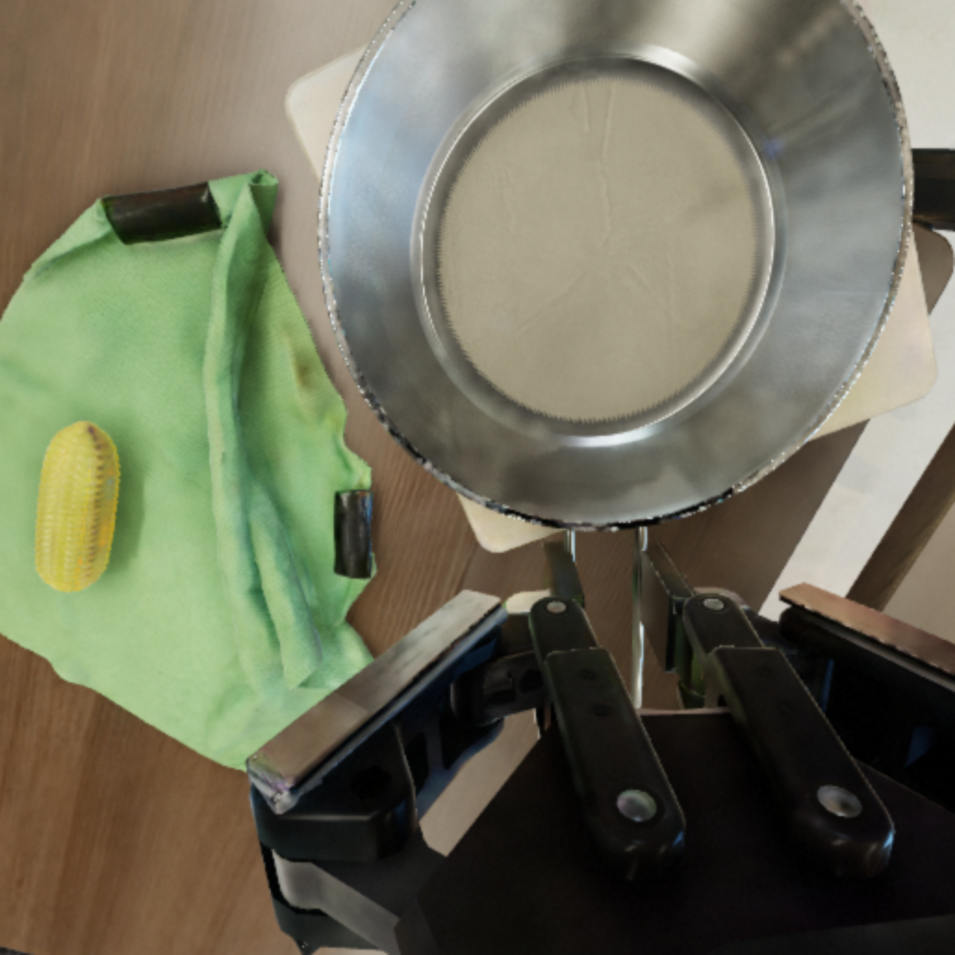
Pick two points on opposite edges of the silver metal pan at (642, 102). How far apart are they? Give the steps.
True size ≈ 13.8 cm
Edge pixels: (350, 79), (839, 403)
Size in pixels = √((839 − 350)² + (403 − 79)²) = 587 px
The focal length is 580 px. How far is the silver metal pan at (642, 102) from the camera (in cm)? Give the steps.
Distance = focal length × true size / size in pixels = 580 × 13.8 / 587 = 13.6 cm
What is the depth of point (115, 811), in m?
0.373
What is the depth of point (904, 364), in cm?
17.3
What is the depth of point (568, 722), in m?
0.088
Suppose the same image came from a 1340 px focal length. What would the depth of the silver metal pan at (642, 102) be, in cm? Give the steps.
Distance = focal length × true size / size in pixels = 1340 × 13.8 / 587 = 31.5 cm
